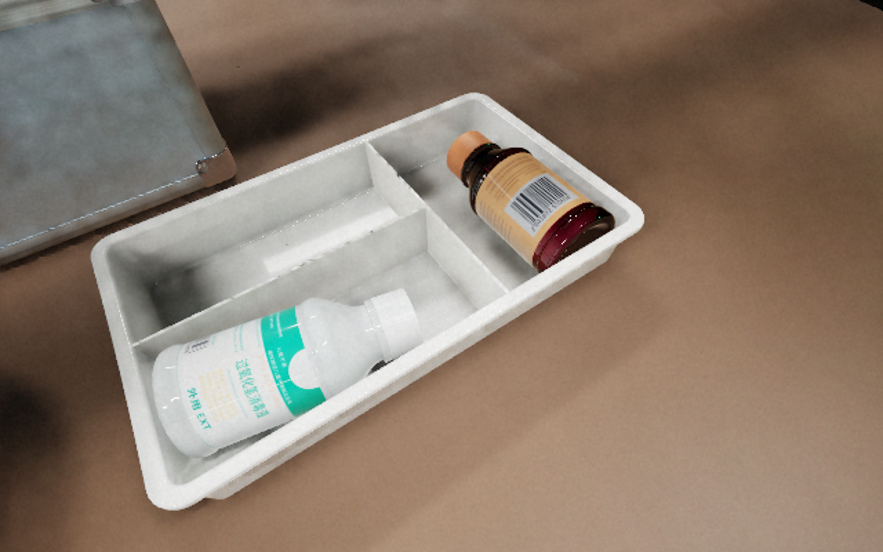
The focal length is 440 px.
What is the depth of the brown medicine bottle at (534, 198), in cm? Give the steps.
Physical size ≈ 4.1 cm
Endpoints: (499, 235), (557, 175)
Size in pixels = √((557 - 499)² + (235 - 175)²) = 83 px
Distance = focal length × physical size / size in pixels = 440 × 4.1 / 83 = 21.7 cm
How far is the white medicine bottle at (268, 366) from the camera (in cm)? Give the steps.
Physical size ≈ 4.1 cm
Endpoints: (252, 320), (287, 420)
Size in pixels = √((287 - 252)² + (420 - 320)²) = 106 px
Distance = focal length × physical size / size in pixels = 440 × 4.1 / 106 = 17.0 cm
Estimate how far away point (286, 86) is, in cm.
36.6
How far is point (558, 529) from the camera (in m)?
0.169
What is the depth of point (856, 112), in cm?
32.7
